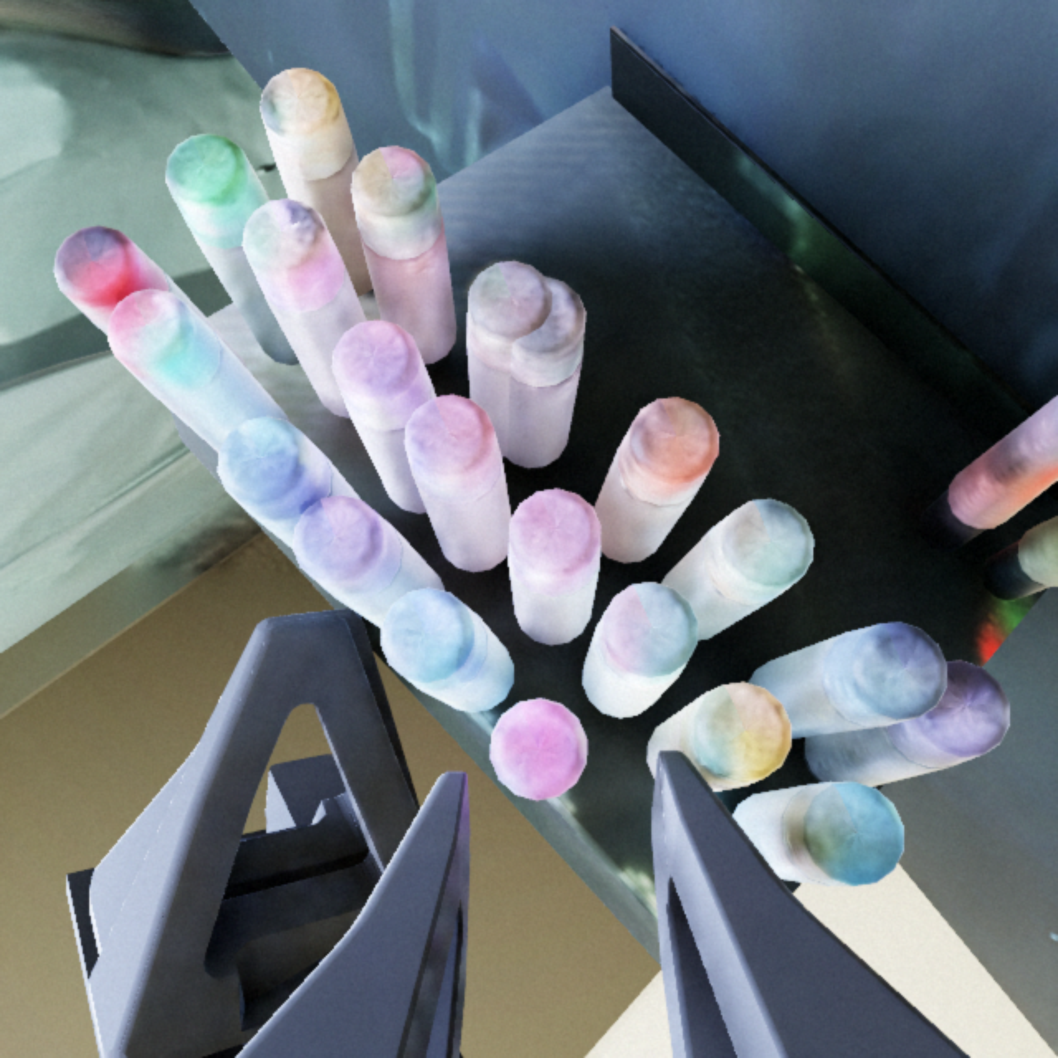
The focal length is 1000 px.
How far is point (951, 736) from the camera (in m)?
0.12
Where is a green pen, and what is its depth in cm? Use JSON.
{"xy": [1040, 566], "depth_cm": 17.1}
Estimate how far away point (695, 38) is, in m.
0.20
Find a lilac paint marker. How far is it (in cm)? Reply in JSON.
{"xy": [359, 574], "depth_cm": 12.3}
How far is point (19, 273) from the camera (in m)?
0.56
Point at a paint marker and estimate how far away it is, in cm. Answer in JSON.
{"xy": [538, 743], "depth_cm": 11.6}
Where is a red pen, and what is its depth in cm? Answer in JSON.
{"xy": [996, 478], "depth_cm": 16.1}
